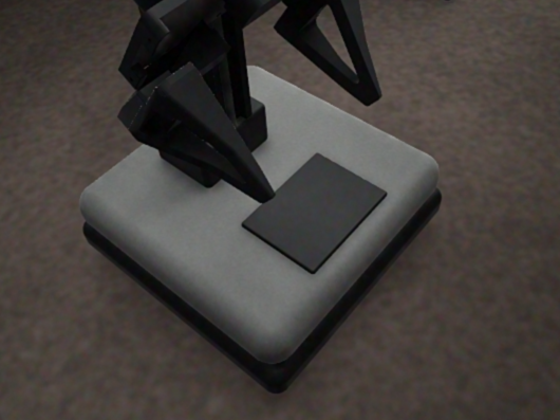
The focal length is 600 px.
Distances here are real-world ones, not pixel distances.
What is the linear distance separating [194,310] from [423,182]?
438mm

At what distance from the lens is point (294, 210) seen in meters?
0.971

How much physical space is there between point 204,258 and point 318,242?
0.179m

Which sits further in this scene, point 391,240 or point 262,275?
point 391,240

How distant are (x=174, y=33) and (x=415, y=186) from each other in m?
0.759

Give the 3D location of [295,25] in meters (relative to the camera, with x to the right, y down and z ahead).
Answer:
(0.009, -0.108, 0.349)

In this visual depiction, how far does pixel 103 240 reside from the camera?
107.3cm

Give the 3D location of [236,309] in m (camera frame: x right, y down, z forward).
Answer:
(-0.064, 0.145, 0.877)

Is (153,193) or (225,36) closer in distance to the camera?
(225,36)

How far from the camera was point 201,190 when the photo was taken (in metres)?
1.014

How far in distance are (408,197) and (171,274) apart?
1.335ft

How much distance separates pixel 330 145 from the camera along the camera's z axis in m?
1.064

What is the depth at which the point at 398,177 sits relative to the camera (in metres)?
1.011

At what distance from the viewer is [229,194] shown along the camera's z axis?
39.64 inches

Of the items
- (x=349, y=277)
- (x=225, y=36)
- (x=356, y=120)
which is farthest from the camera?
(x=356, y=120)

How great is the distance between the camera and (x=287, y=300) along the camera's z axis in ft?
2.878

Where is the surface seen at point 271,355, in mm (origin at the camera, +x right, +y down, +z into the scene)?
(-13, 209, 861)

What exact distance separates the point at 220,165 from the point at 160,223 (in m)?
0.693

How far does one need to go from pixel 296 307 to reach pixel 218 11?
0.598 m

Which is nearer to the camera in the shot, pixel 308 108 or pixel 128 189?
pixel 128 189

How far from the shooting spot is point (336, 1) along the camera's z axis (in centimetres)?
31.4

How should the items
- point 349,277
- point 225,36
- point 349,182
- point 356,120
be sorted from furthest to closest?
point 356,120
point 349,182
point 349,277
point 225,36

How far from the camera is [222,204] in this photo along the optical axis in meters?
0.994
